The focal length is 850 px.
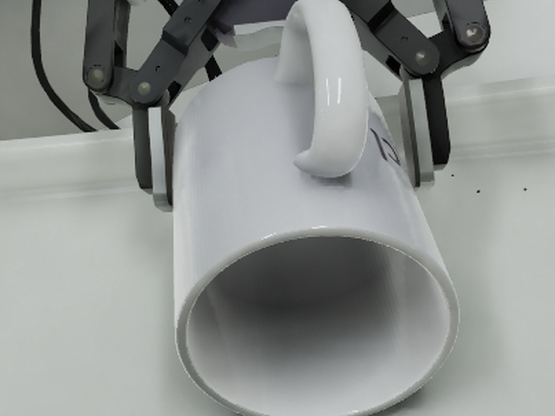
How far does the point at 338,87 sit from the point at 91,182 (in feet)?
0.62

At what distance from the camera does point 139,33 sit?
1159 mm

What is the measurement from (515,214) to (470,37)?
0.261 ft

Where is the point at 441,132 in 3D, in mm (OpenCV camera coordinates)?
(56, -27, 309)

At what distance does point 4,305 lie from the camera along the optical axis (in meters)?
0.34

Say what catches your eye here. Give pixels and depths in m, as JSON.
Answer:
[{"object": "white mug", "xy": [313, 218], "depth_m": 0.235}]

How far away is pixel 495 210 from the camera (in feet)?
1.16

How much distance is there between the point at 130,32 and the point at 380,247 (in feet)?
3.00

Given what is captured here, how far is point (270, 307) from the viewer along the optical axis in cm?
31.7

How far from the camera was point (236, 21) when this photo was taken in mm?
312

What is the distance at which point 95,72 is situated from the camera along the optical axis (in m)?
0.31

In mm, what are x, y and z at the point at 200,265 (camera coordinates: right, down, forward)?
(-22, 16, 243)

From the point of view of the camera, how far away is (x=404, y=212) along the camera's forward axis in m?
0.25

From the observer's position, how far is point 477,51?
1.020 feet
